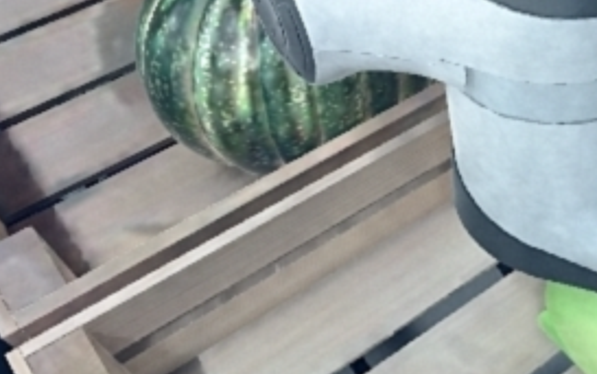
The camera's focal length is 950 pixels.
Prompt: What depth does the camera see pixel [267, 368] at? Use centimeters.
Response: 62.1

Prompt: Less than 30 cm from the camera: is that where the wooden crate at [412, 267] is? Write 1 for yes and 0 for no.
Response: 0

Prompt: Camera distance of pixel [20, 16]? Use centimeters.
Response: 75.1

